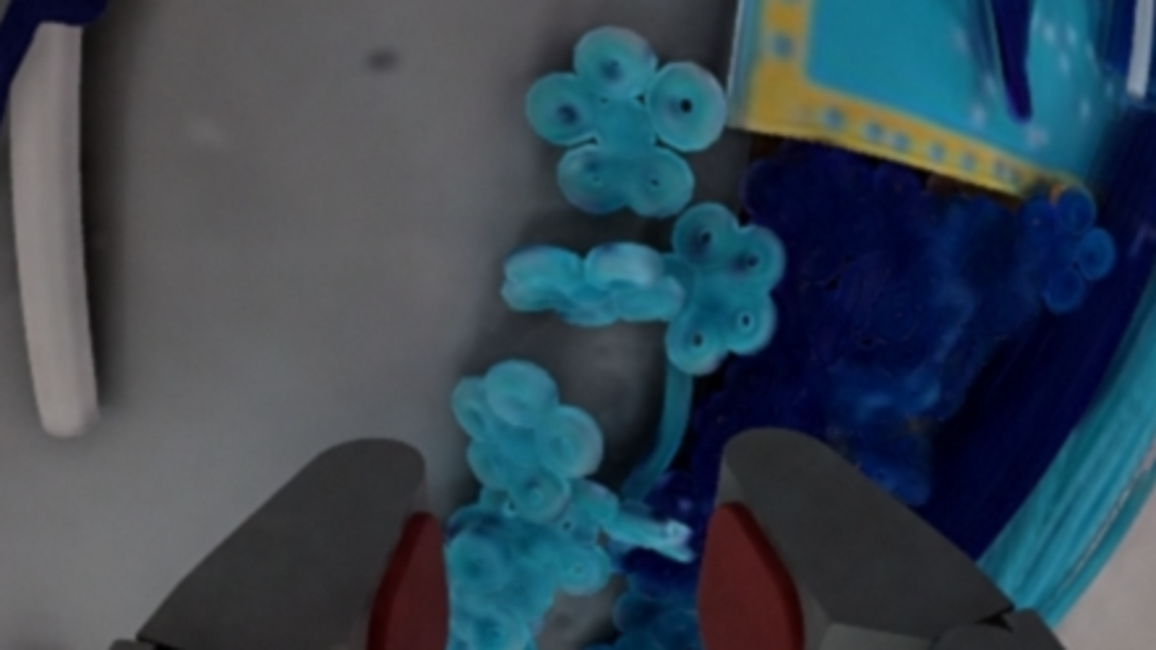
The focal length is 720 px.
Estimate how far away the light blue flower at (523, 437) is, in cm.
14.8
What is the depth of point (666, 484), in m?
0.170
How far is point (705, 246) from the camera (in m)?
0.146
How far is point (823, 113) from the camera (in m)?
0.140
